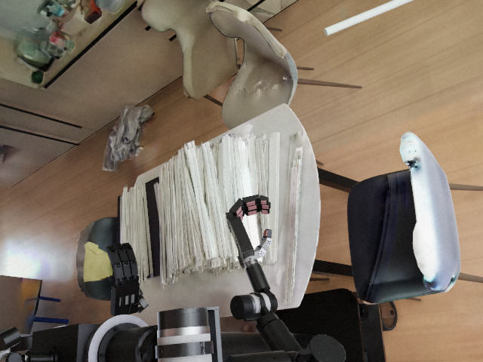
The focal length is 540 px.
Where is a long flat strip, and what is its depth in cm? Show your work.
Position in the image: (293, 206)
Endpoints: (286, 305), (295, 167)
Size in pixels = sqrt((295 - 286)**2 + (305 - 167)**2) = 138 px
True size ~ 50.4 cm
Distance = focal length * true size / size in pixels = 540 * 50.4 / 138 = 197.2 cm
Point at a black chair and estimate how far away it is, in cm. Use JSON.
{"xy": [400, 210], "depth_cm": 199.0}
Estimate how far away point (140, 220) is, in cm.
274.6
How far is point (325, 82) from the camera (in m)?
2.69
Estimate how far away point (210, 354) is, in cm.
126.1
